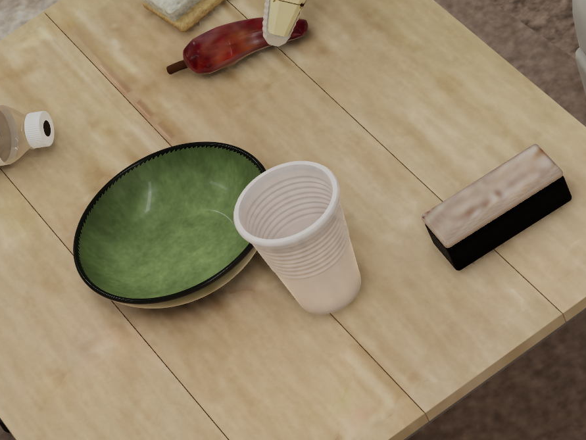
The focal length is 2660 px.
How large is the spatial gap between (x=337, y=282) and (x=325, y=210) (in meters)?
0.071

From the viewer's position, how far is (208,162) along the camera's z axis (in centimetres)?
263.1

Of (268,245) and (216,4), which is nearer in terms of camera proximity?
(268,245)

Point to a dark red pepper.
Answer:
(212, 54)

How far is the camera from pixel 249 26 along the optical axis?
2760 millimetres

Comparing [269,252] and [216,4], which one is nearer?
[269,252]

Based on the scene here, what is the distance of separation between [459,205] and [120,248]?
363mm

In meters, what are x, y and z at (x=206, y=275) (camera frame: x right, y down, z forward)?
(-0.084, 0.053, 2.564)

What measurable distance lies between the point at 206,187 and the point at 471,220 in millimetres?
316

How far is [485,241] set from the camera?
2453mm

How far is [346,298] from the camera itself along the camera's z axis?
8.123 feet

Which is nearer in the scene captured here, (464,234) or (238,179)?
(464,234)

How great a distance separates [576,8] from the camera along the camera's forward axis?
298.6cm

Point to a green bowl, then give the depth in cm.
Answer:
(168, 238), 261.7 cm

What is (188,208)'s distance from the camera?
8.641 ft

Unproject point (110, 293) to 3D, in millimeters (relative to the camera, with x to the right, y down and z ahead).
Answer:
(-174, 70, 2540)

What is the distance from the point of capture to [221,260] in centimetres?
257.0

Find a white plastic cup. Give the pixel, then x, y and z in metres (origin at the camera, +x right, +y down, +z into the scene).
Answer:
(311,227), at (0.016, 0.007, 2.385)

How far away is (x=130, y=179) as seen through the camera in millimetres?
2641

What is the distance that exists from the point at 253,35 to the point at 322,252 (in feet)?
1.347
